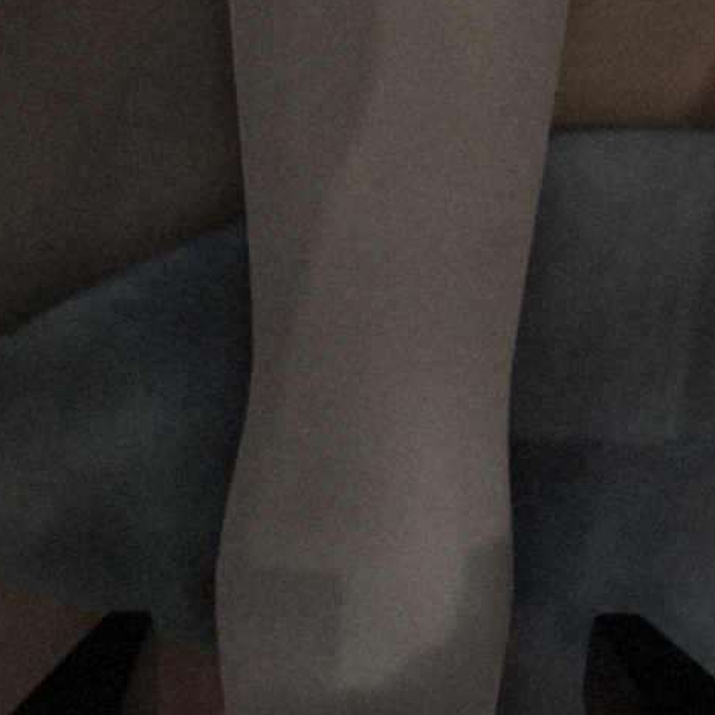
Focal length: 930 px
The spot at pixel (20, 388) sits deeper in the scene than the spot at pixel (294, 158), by 1.3 inches.
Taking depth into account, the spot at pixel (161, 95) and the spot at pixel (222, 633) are 1.9 inches apart.
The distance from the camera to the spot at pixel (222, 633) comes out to 3.0 inches.
